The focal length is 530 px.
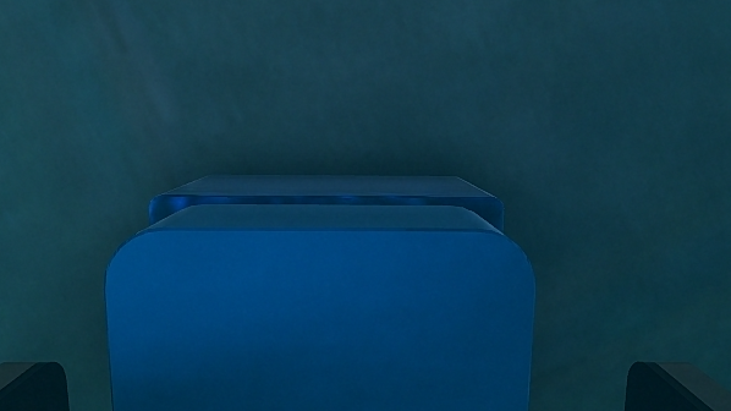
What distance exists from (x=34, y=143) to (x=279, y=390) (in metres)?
0.094

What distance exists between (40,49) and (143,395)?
9.1 centimetres

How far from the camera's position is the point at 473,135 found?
130mm

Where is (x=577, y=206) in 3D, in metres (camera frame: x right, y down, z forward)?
(0.053, 0.000, 0.133)

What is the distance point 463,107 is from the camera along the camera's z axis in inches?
5.06

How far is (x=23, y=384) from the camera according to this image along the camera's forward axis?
7.0 centimetres

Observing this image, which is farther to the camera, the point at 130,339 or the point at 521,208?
the point at 521,208

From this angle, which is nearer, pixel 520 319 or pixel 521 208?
pixel 520 319

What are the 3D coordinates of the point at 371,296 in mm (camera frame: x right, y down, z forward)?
(1, 13, 74)

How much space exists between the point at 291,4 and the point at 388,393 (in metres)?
0.090

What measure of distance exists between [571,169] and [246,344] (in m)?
0.093

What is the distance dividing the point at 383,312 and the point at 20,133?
105 mm

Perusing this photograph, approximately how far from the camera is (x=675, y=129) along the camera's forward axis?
0.430ft

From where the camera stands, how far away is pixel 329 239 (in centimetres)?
7.3

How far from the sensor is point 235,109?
0.417ft

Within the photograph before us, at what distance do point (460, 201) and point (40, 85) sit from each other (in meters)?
0.103

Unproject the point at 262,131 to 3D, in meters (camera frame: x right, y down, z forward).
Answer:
(-0.025, -0.018, 0.128)

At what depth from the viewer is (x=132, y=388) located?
75mm

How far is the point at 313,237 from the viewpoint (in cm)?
7.2

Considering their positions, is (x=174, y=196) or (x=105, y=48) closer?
(x=174, y=196)

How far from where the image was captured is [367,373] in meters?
0.076
